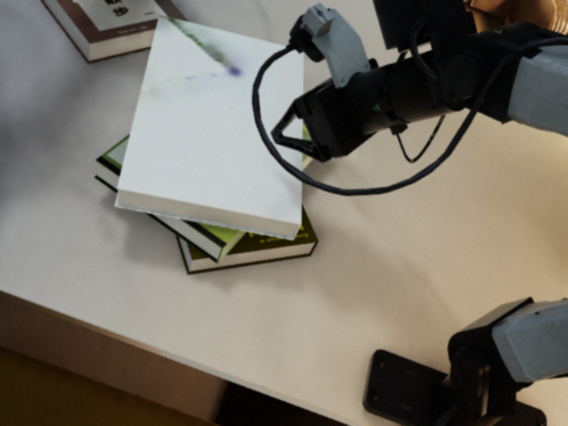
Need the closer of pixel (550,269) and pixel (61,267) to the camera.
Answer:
pixel (61,267)
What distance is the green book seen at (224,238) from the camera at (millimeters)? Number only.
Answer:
699
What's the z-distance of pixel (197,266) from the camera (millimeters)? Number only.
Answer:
728
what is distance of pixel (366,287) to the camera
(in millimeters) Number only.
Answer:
789
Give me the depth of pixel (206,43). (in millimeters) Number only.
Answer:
835
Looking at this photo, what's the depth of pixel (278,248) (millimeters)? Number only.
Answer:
757
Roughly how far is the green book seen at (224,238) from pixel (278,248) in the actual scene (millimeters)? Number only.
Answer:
81
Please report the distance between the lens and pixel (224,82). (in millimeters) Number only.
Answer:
801
